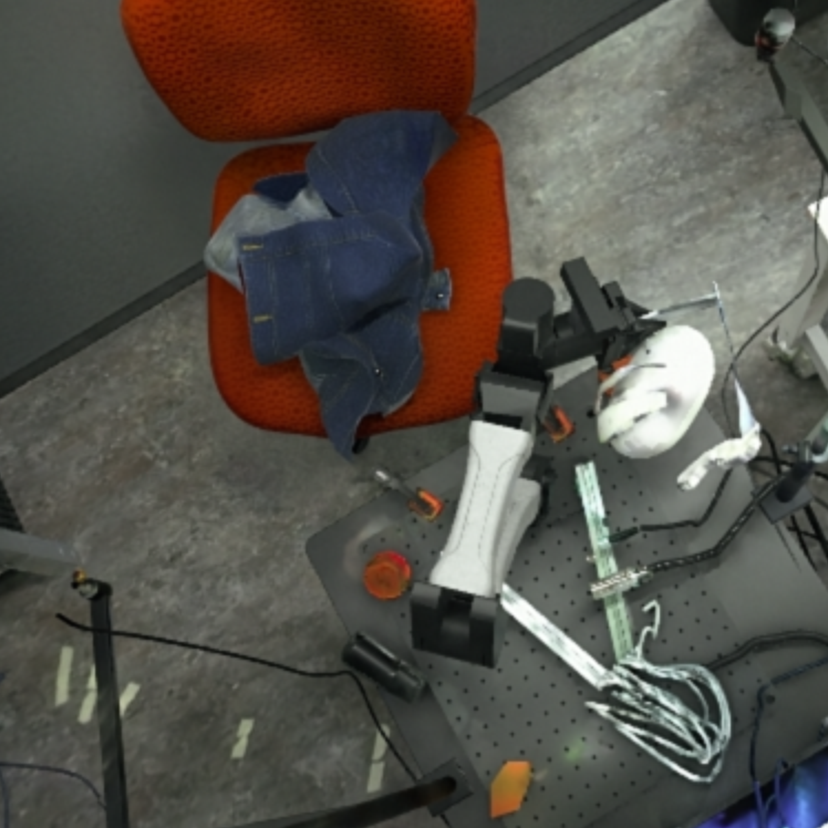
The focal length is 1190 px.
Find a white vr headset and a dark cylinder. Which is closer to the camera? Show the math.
White vr headset: pixel (678, 381), depth ≈ 136.8 cm
Dark cylinder: pixel (406, 685), depth ≈ 152.6 cm
Comparison: 136.8 < 152.6
Answer: white vr headset
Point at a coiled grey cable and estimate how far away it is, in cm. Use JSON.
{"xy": [663, 671], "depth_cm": 149.9}
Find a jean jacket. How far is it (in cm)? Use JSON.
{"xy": [361, 308], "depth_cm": 175.3}
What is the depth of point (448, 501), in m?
1.616
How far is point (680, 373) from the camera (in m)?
1.370
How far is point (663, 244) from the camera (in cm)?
246.6
